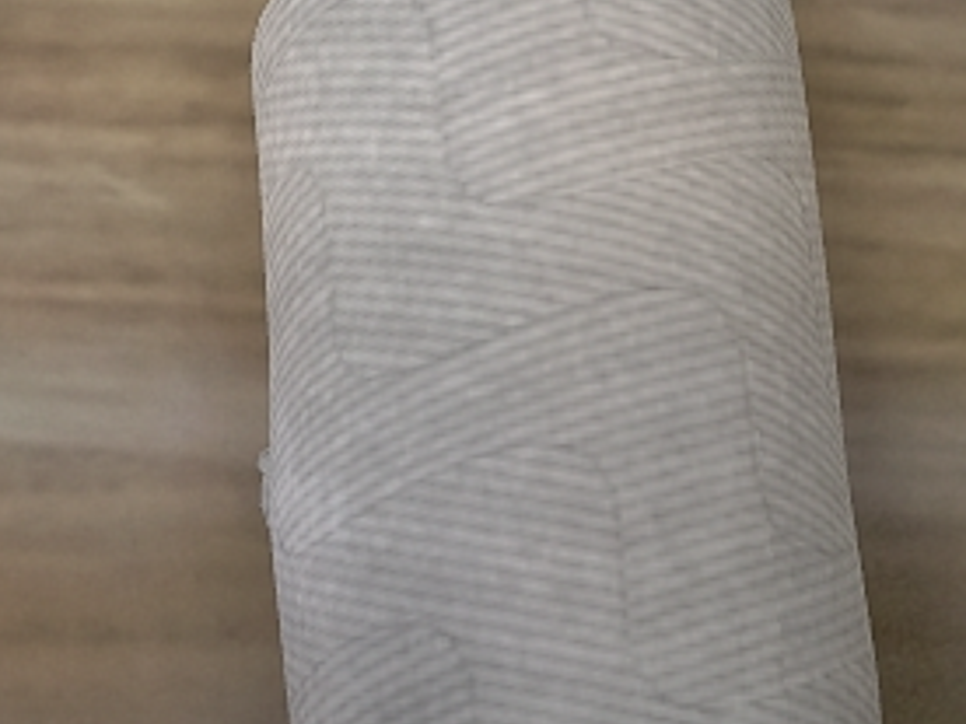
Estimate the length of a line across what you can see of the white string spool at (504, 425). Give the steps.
True size: about 4.7 cm
Opposite edges: (269, 437), (839, 409)
Apparent size = sqrt((839 - 269)^2 + (437 - 409)^2) = 571 px
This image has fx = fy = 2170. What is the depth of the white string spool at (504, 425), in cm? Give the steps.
Depth = focal length * true size / apparent size = 2170 * 4.7 / 571 = 17.9 cm
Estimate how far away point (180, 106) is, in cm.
22.6
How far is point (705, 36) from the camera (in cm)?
17.9
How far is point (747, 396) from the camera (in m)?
0.171
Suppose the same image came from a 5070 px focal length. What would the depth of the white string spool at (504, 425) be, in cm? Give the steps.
Depth = focal length * true size / apparent size = 5070 * 4.7 / 571 = 41.7 cm
